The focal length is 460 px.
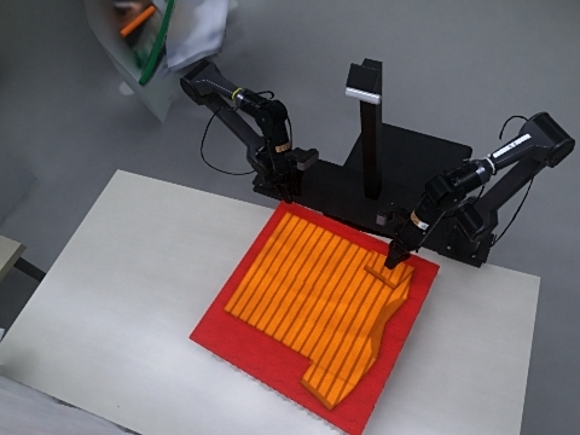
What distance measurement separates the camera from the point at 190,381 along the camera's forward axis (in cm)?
121.8

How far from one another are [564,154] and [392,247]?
412 mm

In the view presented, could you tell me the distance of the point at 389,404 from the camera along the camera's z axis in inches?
43.37

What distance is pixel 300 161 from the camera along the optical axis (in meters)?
1.114

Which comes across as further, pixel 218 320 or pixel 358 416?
pixel 218 320

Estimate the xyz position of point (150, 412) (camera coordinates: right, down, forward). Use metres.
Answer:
(-0.353, 0.497, 1.196)

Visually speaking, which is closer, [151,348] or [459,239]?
[459,239]

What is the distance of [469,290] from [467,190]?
0.394 meters

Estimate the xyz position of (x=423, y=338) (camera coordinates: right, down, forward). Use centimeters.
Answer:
(34.6, 31.5, 116.4)

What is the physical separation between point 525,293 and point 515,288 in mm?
26

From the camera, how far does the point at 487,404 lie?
1062 mm

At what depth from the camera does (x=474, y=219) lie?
110.9cm

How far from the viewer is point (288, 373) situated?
1.084 meters

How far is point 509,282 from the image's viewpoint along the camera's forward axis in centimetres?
119.8

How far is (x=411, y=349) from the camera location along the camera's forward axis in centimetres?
115.6

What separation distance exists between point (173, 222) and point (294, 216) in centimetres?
42.4

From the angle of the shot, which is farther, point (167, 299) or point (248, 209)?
point (248, 209)
